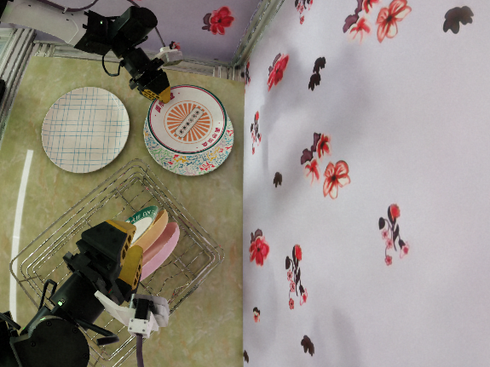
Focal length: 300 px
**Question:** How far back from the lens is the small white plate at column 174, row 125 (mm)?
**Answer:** 643

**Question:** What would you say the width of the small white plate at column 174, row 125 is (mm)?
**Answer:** 180

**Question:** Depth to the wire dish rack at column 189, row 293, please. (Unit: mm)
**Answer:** 588

